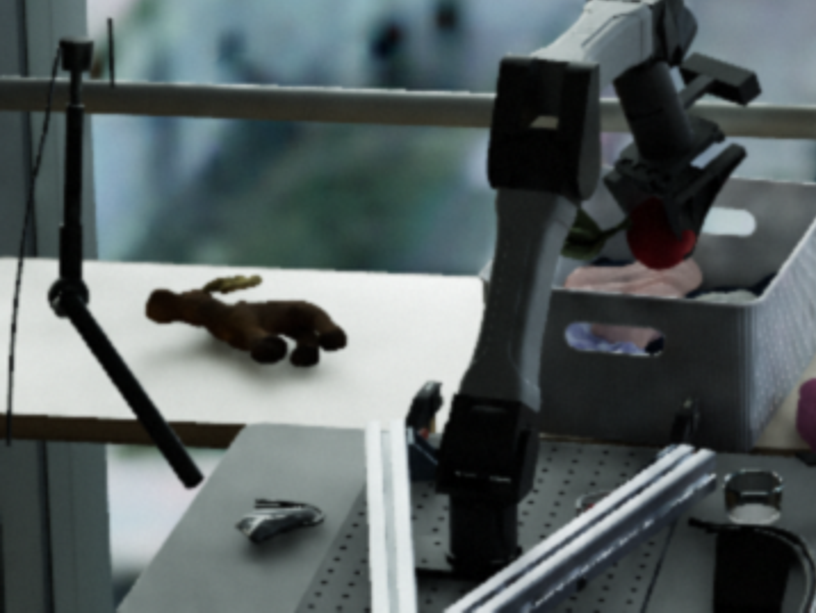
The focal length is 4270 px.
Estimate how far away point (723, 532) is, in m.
3.943
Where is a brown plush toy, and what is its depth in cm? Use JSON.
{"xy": [235, 324], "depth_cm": 442.7}
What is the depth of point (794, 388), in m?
4.362
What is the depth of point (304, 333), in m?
4.449
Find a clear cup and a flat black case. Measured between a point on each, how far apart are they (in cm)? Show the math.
Clear cup: pixel (764, 495), depth: about 397.7 cm
Flat black case: pixel (755, 577), depth: about 384.7 cm
Gap in the image plane: about 6.2 cm
Depth gap = 397.7 - 384.7 = 13.0 cm
Distance = sqrt(gap in the image plane^2 + depth gap^2) = sqrt(6.2^2 + 13.0^2) = 14.4 cm
